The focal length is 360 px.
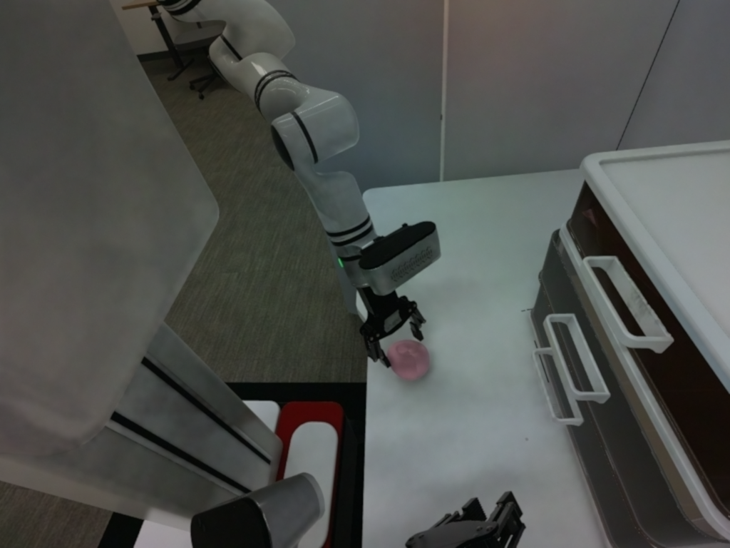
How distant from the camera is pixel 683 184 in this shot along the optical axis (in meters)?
0.35

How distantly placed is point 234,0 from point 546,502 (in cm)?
69.9

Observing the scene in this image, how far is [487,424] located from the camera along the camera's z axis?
503 mm

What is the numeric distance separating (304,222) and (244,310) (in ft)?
2.10

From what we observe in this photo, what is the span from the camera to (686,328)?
0.840 feet

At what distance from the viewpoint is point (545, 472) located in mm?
456

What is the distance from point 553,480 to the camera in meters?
0.45

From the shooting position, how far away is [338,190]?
0.39 metres

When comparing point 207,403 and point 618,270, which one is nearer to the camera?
point 618,270

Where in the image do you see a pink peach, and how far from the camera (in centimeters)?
[405, 362], 52.7 centimeters

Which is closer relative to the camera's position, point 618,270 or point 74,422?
point 74,422

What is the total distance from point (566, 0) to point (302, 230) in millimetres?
1572

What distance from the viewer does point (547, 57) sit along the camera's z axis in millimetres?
696

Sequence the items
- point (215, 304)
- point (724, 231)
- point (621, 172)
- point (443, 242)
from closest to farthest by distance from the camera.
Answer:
point (724, 231), point (621, 172), point (443, 242), point (215, 304)

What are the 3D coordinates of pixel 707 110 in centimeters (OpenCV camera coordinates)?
(56.8, -27.1, 59.4)

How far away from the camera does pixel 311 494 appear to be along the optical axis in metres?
0.19

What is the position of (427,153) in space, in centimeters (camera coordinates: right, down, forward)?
(15.1, -29.1, 86.8)

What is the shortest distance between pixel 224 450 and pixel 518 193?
82.7 centimetres
